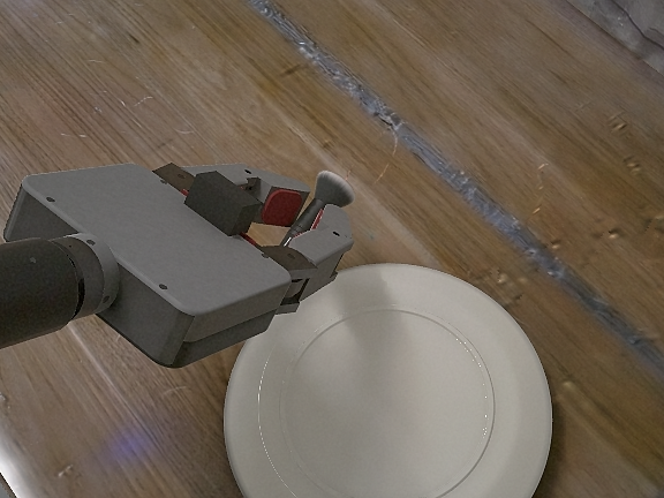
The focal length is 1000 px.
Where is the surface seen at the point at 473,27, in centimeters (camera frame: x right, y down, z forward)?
(15.0, -23.6, 105.8)

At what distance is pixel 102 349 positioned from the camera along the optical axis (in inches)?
32.97

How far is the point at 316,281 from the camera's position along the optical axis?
704 millimetres

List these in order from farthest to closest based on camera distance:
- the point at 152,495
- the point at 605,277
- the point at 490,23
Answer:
the point at 490,23 > the point at 605,277 > the point at 152,495

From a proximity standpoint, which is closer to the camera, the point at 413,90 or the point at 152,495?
the point at 152,495

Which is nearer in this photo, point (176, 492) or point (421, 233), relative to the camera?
point (176, 492)

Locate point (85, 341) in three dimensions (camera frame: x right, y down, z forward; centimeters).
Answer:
(-20.5, 7.7, 84.1)

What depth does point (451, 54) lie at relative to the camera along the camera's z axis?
103.5 cm

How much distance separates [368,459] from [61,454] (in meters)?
0.240

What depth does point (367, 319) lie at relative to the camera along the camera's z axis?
0.816 m

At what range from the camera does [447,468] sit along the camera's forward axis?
754 mm

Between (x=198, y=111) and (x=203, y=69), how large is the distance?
55 mm

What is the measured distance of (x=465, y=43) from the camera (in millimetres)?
1045

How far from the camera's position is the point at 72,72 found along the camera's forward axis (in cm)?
100.6

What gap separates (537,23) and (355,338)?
1.484 feet

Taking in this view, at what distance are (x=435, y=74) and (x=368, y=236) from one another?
215 mm

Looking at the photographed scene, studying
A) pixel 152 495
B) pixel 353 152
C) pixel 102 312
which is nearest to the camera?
pixel 102 312

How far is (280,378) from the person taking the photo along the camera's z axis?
2.616 feet

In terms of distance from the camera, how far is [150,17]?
1.050 meters

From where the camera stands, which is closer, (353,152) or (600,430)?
(600,430)

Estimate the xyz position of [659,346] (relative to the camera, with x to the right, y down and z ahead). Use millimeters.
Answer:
(283, 84, 853)

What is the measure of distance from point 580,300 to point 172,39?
1.609ft

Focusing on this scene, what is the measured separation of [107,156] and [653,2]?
555mm
